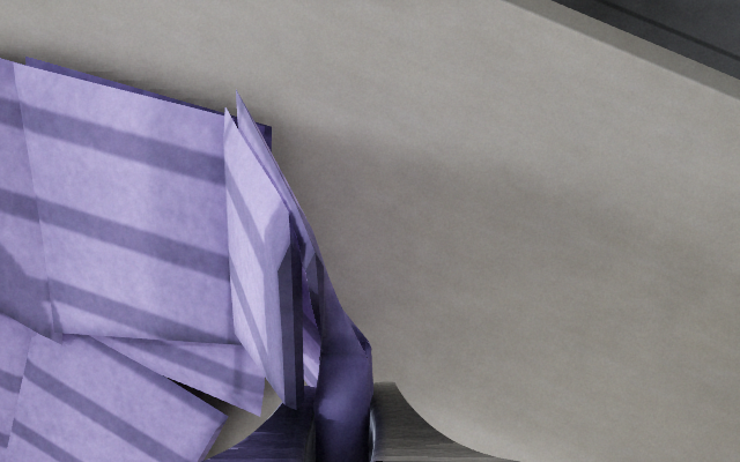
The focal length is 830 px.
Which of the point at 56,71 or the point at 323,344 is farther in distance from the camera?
the point at 56,71

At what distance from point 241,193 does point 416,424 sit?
6.2 centimetres

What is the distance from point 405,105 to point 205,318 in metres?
0.076

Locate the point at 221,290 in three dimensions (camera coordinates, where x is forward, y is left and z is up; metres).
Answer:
(0.212, 0.038, -0.015)

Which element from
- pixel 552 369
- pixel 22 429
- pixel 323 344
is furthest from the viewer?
pixel 22 429

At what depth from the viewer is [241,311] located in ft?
0.657

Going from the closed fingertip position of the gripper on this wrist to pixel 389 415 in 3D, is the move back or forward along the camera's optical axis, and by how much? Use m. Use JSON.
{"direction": "back", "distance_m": 0.029}

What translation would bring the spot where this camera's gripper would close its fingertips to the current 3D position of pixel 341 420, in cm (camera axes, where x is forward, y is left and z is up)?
(-2.4, 0.0, 0.8)

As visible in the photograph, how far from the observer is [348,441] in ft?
0.540

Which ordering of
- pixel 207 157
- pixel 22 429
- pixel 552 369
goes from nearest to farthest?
pixel 207 157 < pixel 552 369 < pixel 22 429

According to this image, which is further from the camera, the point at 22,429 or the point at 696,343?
the point at 22,429

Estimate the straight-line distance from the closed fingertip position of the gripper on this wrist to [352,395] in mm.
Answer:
27

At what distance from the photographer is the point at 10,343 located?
0.256 meters

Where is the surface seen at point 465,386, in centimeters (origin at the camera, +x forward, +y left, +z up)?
(23.3, -2.7, -4.4)

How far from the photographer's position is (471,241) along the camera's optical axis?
0.214 metres

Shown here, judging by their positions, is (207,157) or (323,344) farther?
(207,157)

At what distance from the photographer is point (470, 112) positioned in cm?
19.9

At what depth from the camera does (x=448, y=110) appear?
200mm

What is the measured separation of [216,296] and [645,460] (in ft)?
0.415

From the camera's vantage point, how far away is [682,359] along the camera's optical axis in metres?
0.215

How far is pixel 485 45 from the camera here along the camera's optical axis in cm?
19.2

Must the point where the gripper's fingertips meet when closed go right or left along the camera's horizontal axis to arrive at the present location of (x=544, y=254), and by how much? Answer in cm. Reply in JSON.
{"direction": "right", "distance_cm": 5.0}

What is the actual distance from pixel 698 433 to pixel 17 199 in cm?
19.6

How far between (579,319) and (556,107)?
0.189 feet

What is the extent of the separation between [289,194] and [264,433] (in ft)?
0.146

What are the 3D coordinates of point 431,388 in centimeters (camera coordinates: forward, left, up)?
(23.6, -1.8, -4.5)

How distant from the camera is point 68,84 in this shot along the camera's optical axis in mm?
205
